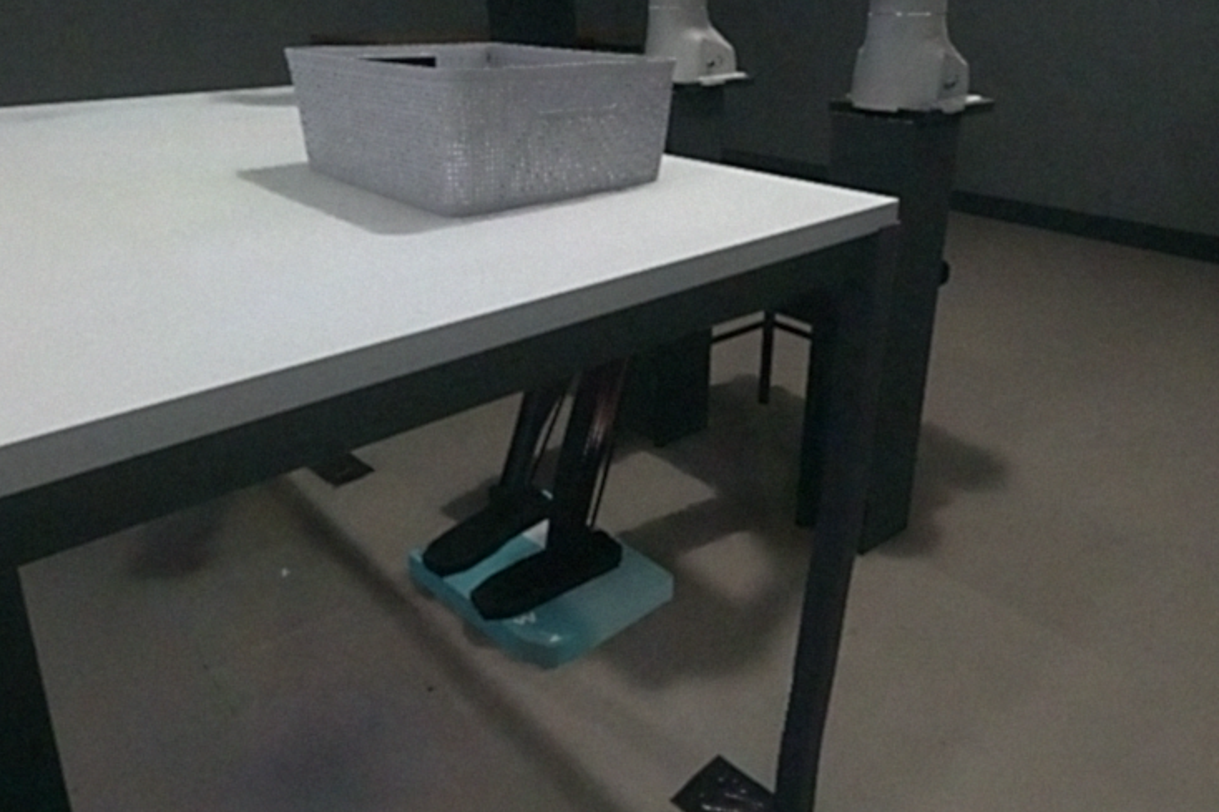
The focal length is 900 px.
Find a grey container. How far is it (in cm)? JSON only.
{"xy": [530, 130], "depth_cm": 80.4}
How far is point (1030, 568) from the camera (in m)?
1.54
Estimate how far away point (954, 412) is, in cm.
210.0
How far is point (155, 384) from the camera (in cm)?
46.5
